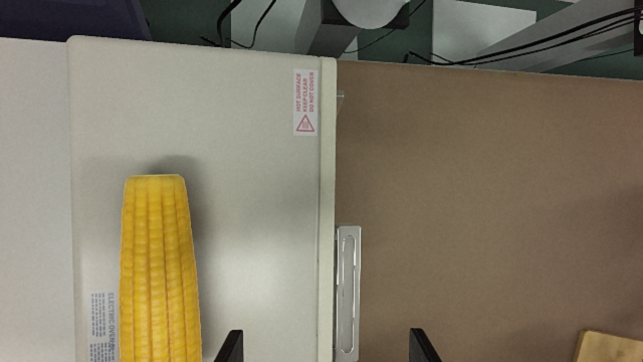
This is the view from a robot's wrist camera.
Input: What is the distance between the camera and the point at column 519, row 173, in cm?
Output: 54.0 centimeters.
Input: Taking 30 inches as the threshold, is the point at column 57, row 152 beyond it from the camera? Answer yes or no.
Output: No.
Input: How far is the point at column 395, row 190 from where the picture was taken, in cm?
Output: 49.3 centimeters.
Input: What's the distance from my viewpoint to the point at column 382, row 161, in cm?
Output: 48.6 centimeters.
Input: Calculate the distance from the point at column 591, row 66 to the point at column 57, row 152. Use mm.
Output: 2015 millimeters.
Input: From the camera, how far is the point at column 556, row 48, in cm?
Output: 97.2 centimeters.
